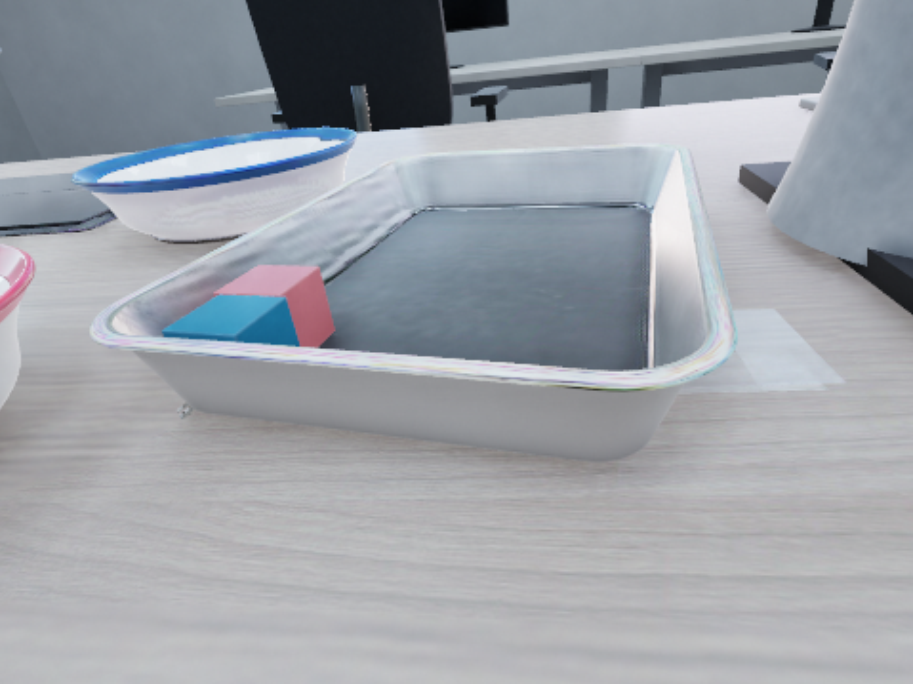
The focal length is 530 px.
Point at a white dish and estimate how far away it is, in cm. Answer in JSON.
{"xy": [227, 180], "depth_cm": 23.1}
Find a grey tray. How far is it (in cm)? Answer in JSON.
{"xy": [700, 328], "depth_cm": 9.4}
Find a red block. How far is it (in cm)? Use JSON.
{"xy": [281, 277], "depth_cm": 14.3}
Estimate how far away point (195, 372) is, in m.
0.113
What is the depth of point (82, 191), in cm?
40.8
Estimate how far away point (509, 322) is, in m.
0.151
